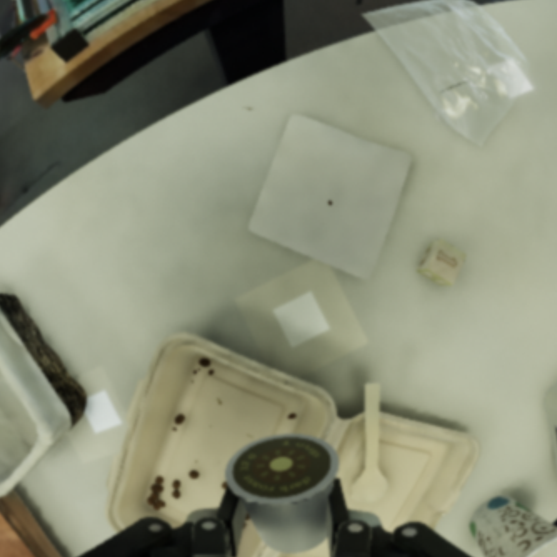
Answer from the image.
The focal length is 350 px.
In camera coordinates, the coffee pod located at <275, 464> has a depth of 6 inches.
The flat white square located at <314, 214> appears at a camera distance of 12 inches.
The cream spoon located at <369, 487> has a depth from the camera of 12 inches.
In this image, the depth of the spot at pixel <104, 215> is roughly 13 inches.
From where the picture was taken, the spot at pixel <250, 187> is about 12 inches away.
